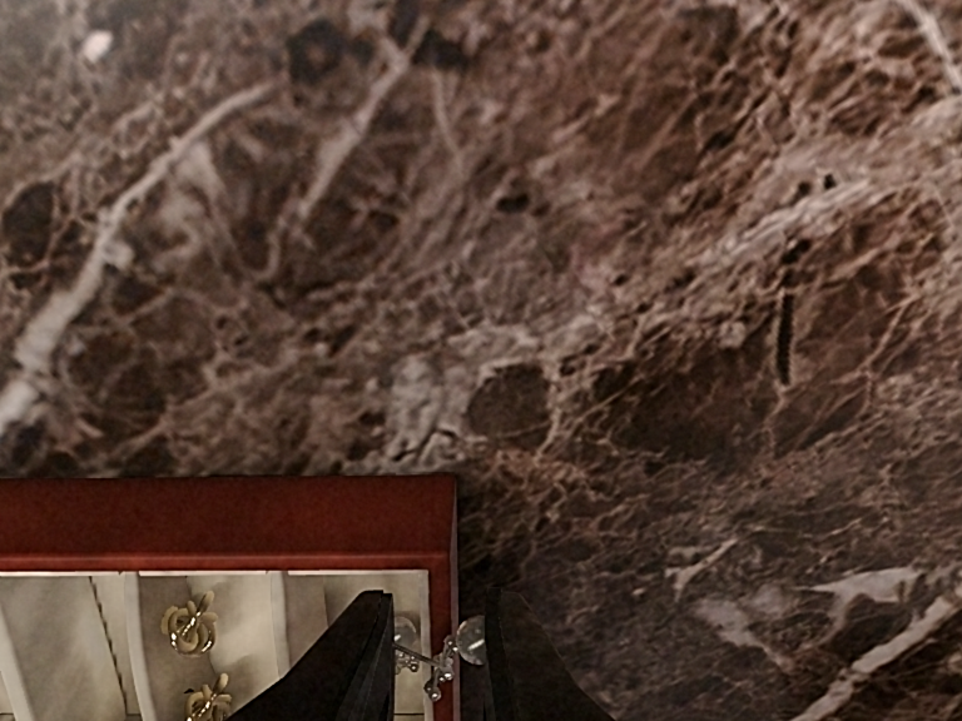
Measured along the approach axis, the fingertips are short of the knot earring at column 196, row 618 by 1.6 cm.
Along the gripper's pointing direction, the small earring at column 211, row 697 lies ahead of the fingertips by 1.7 cm.
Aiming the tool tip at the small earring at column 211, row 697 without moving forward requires 4.5 cm left and 3.1 cm down.
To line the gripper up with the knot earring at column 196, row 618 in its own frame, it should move 4.4 cm left and 1.2 cm down.
